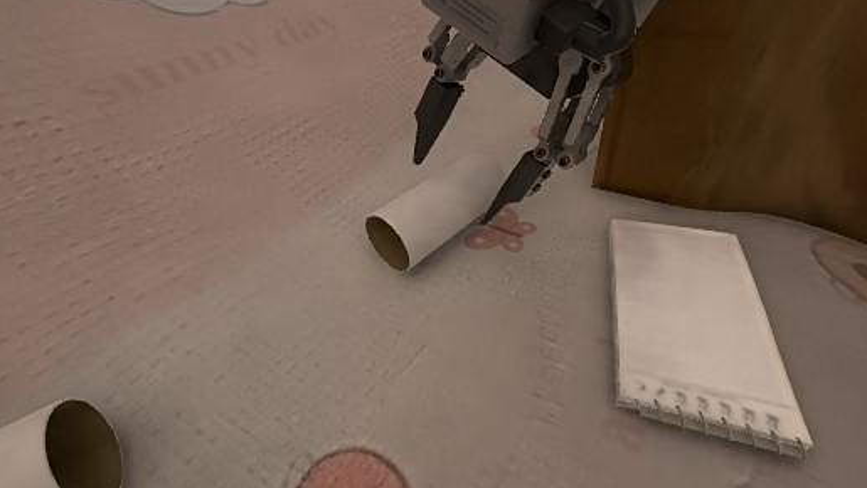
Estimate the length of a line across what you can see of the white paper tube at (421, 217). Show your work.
Real size ≈ 10.7 cm
Endpoints: (376, 252), (496, 162)
Apparent size = √((496 - 376)² + (252 - 162)²) = 150 px
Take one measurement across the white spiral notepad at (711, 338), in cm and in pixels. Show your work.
Real size ≈ 7.6 cm
Endpoints: (614, 343), (772, 336)
Apparent size = √((772 - 614)² + (343 - 336)²) = 158 px
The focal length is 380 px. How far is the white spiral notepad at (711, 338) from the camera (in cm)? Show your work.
Depth = focal length · real size / apparent size = 380 · 7.6 / 158 = 18.3 cm
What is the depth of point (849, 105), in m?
0.219
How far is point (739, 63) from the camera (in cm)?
23.1
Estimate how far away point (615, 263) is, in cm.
22.8
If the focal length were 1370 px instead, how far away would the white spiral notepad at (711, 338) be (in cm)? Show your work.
Depth = focal length · real size / apparent size = 1370 · 7.6 / 158 = 65.9 cm
